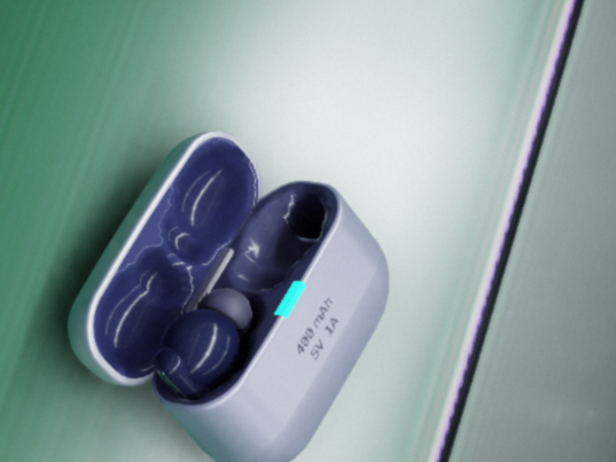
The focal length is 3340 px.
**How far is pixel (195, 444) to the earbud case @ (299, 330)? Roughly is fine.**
approximately 4 centimetres

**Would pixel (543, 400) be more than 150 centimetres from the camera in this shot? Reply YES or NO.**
NO

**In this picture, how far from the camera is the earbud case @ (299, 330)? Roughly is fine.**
approximately 67 centimetres

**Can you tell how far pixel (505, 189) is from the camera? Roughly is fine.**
approximately 73 centimetres

